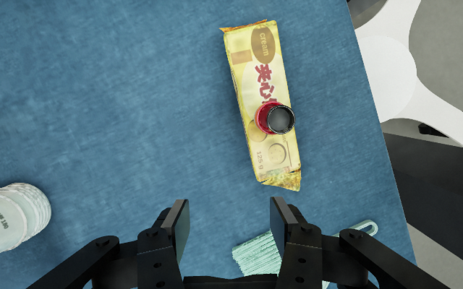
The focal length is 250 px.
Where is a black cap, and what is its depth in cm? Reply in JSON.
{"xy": [278, 120], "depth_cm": 23.8}
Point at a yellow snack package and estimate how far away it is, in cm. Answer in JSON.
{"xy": [256, 85], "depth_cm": 25.6}
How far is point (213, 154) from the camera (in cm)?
31.5
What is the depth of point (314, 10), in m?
0.29
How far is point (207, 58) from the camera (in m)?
0.30
